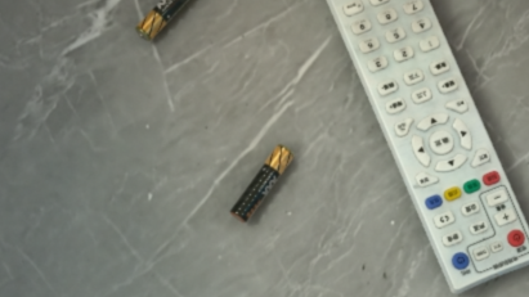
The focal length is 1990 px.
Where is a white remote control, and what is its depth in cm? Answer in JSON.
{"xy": [454, 203], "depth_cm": 99.3}
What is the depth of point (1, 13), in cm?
101.7
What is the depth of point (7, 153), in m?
0.998
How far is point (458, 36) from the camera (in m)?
1.034
